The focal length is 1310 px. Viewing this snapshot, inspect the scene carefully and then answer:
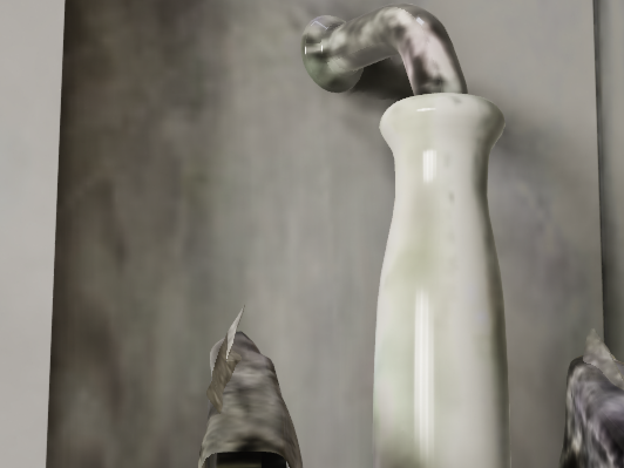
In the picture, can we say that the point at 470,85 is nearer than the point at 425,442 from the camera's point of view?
No

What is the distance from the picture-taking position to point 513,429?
0.778ft

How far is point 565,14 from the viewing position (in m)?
0.263

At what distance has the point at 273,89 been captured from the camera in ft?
0.706

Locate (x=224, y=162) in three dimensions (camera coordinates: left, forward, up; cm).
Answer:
(1.4, 20.7, 1.1)

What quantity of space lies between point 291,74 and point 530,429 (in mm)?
79

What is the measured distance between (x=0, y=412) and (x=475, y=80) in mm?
123

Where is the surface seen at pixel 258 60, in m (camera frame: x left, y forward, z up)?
(0.009, 0.214, 0.028)

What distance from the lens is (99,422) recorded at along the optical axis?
0.612 feet

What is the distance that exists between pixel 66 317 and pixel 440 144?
0.059 metres

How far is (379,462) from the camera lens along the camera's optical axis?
18.6 cm

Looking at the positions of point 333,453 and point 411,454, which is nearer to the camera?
point 411,454

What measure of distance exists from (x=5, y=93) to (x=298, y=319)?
0.068 m

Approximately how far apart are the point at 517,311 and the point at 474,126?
0.061m

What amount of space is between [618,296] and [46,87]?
0.140m

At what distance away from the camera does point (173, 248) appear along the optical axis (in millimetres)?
199

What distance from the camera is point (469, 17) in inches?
9.70

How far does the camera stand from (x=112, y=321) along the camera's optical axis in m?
0.190

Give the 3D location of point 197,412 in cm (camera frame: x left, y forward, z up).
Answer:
(1.7, 19.7, -2.7)

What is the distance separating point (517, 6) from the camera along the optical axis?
25.5cm

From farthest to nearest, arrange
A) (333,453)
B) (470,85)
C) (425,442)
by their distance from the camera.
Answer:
(470,85)
(333,453)
(425,442)

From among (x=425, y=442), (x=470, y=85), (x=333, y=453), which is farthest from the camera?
(x=470, y=85)
